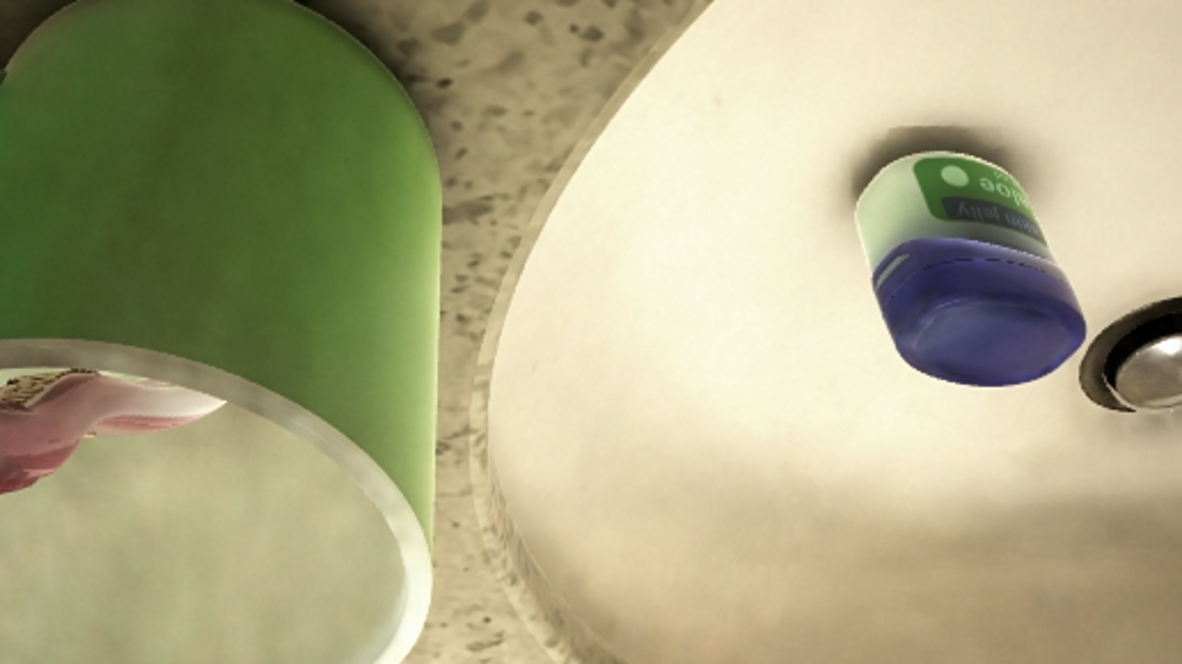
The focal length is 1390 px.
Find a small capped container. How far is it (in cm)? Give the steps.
Pixel: (956, 289)
Opposite edges: (904, 158), (1017, 384)
Size in the image = sqrt((1017 - 904)^2 + (384 - 158)^2) = 253 px
Real size ≈ 6.7 cm
Distance = focal length * real size / size in the image = 1390 * 6.7 / 253 = 36.8 cm
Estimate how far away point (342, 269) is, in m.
0.17
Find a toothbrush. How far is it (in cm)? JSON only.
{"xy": [44, 410], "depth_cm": 14.0}
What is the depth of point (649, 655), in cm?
39.8
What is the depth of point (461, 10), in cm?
20.8
